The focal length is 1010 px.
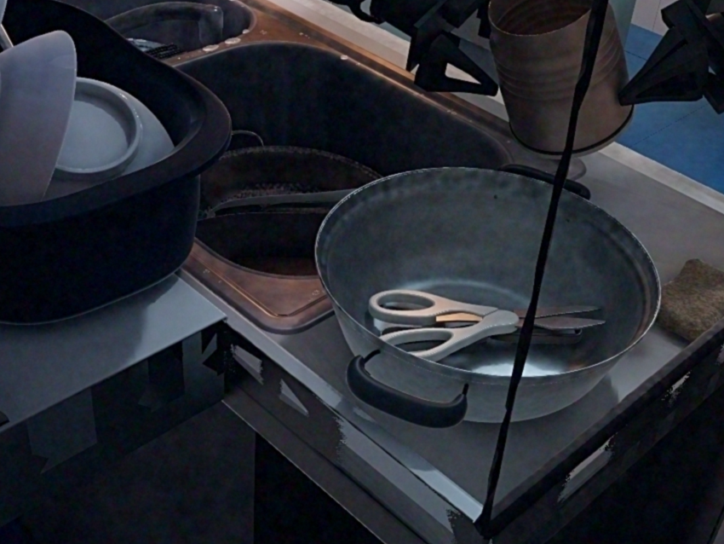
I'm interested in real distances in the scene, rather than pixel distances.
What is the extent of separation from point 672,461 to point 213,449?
0.85 metres

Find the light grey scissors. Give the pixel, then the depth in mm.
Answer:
(492, 324), 827 mm

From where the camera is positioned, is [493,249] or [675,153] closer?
[493,249]

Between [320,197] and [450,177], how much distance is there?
345 mm

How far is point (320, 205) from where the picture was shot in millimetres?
1224

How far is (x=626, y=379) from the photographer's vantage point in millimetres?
829

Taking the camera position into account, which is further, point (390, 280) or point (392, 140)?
point (392, 140)

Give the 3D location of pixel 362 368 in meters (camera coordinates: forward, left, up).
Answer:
(0.694, 0.000, -0.067)

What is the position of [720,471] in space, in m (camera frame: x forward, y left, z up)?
(1.080, -0.384, -0.214)

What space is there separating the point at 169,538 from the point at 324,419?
2.671 ft

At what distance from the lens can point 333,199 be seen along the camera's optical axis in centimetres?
122.6

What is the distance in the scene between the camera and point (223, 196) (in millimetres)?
1312

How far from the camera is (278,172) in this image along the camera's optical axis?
133.1cm

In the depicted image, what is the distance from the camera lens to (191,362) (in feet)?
2.51

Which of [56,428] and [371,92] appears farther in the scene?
[371,92]

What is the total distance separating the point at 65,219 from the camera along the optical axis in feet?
2.12

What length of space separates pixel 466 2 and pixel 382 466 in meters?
0.52

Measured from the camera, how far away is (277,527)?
88.1 centimetres
